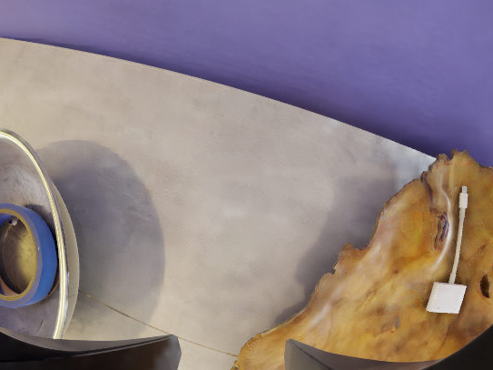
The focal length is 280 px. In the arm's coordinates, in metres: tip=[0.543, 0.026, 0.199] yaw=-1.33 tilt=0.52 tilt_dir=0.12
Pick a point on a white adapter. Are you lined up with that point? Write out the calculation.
White adapter: at (448, 297)
Where the gripper would land: (234, 295)
Gap right in the image ≈ 0.183 m
Gap up in the image ≈ -0.020 m
Image right, in the arm's axes = (cos(yaw), sin(yaw)) = (cos(-1.33), sin(-1.33)) = (0.238, -0.971)
Image up, in the arm's axes = (-sin(yaw), cos(yaw)) = (0.971, 0.238)
Move = gap right × image right + gap up × image up = 0.183 × (0.238, -0.971) + (-0.020) × (0.971, 0.238) = (0.024, -0.182) m
Target = tip + move = (0.543, 0.026) + (0.024, -0.182) = (0.567, -0.156) m
Distance to move = √(0.024² + (-0.182)²) = 0.184 m
Lined up (within 0.02 m)? 0.184 ≥ 0.02, so no
